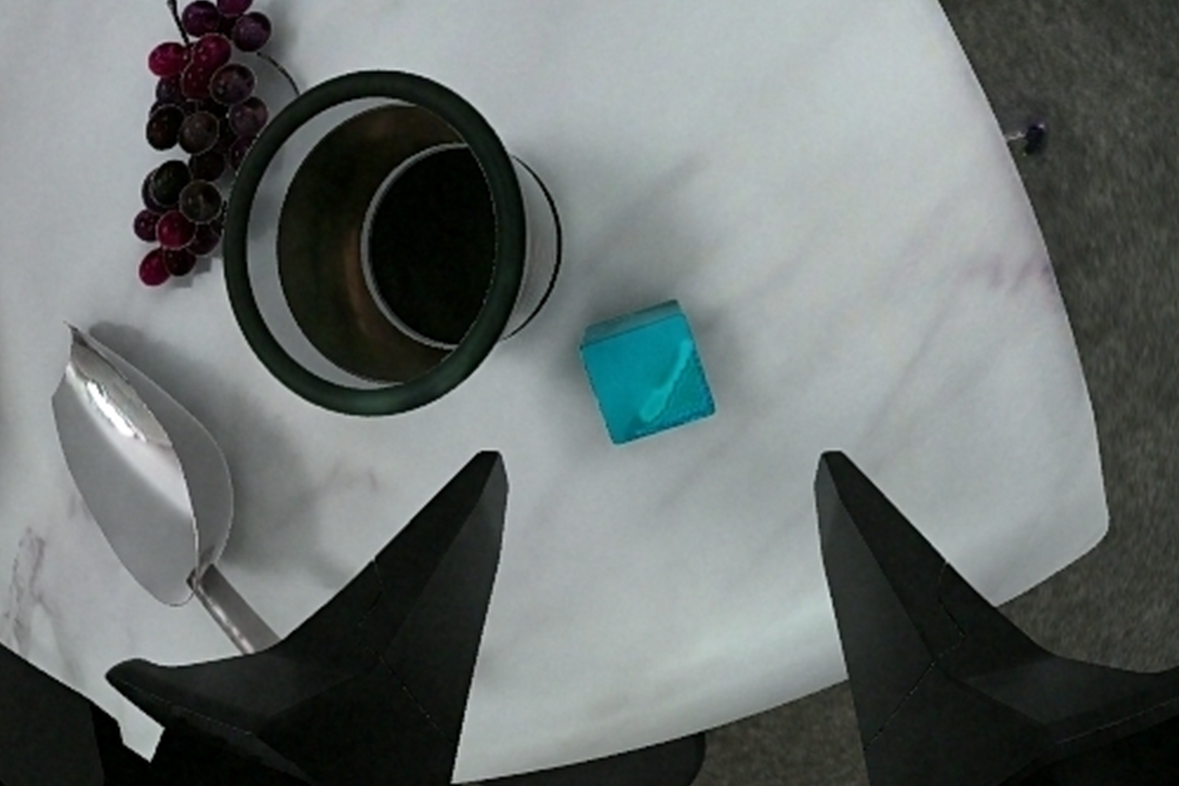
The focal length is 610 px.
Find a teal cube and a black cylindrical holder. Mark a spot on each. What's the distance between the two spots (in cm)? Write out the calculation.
Teal cube: pixel (651, 371), depth ≈ 20.6 cm
Black cylindrical holder: pixel (392, 208), depth ≈ 22.9 cm
Offset across the image ≈ 12.6 cm
Depth offset = 22.9 - 20.6 = 2.3 cm
Distance = √(offset across the image² + depth offset²) = √(12.6² + 2.3²) = 12.8 cm
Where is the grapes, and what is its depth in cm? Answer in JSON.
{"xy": [180, 215], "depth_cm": 19.3}
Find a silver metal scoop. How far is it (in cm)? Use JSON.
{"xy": [154, 475], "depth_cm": 23.7}
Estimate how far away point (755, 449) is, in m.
0.253
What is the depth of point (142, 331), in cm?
23.2
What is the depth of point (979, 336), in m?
0.251
